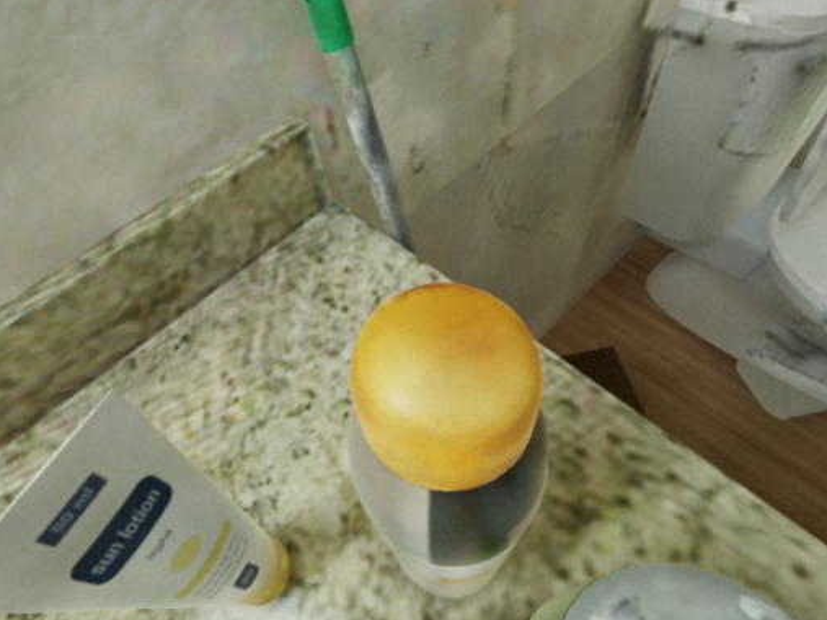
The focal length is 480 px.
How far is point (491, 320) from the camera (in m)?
0.09
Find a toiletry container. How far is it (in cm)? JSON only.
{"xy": [460, 552], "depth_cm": 11.1}
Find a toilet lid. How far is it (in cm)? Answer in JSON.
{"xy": [816, 168], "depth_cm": 69.2}
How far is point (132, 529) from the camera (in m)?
0.14
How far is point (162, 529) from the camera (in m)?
0.15
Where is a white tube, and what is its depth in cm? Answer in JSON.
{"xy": [85, 539], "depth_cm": 13.2}
